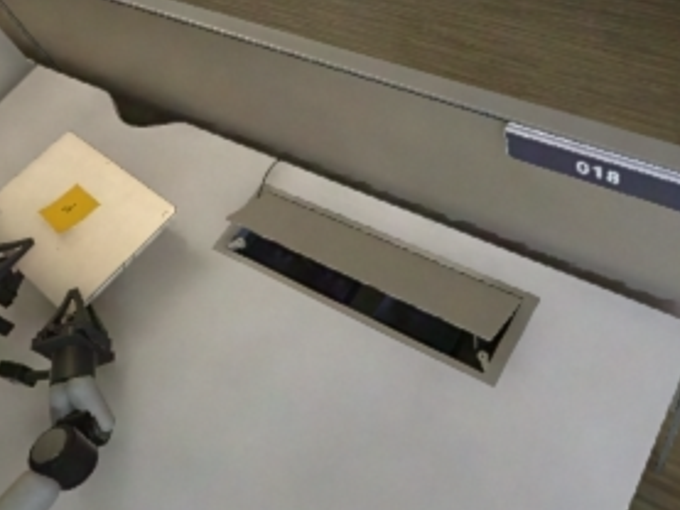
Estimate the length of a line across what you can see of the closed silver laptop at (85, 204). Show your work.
True size ≈ 21.8 cm
Edges: (19, 270), (122, 168)
Size in pixels = √((122 - 19)² + (270 - 168)²) = 145 px
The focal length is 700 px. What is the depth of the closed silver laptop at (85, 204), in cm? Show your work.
Distance from the camera = focal length · true size / size in pixels = 700 · 21.8 / 145 = 105.2 cm
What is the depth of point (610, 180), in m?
0.765
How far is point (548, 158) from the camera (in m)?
0.794
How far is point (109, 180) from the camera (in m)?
1.132
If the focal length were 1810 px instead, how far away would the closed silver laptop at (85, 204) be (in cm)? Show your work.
Distance from the camera = focal length · true size / size in pixels = 1810 · 21.8 / 145 = 272.1 cm
